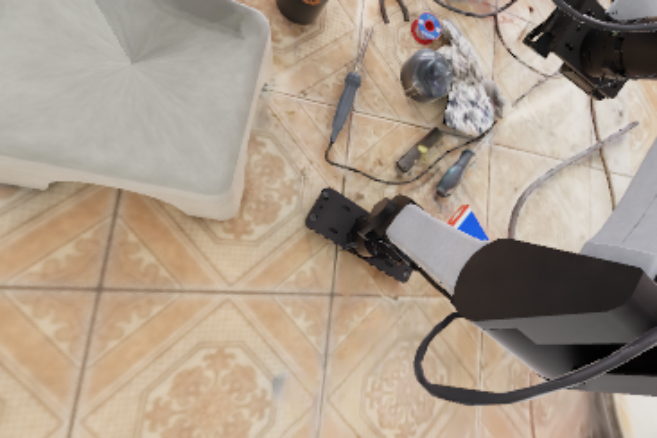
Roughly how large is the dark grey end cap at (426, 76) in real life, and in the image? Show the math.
True size ≈ 9.9 cm
Edge pixels: (426, 48), (426, 104)
Apparent size = 104 - 48 = 56 px
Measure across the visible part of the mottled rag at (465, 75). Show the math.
True size ≈ 20.1 cm
Edge pixels: (462, 34), (470, 136)
Apparent size = sqrt((470 - 462)^2 + (136 - 34)^2) = 102 px
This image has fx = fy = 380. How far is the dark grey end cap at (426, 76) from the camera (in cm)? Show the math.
Depth = focal length * true size / apparent size = 380 * 9.9 / 56 = 67.2 cm
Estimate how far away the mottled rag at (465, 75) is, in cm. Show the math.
Depth = focal length * true size / apparent size = 380 * 20.1 / 102 = 74.9 cm
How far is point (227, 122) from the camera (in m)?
0.411
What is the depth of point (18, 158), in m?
0.344
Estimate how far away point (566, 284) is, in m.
0.202
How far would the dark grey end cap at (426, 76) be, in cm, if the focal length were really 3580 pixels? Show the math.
Depth = focal length * true size / apparent size = 3580 * 9.9 / 56 = 632.9 cm
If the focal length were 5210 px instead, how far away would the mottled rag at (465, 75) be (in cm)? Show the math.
Depth = focal length * true size / apparent size = 5210 * 20.1 / 102 = 1026.7 cm
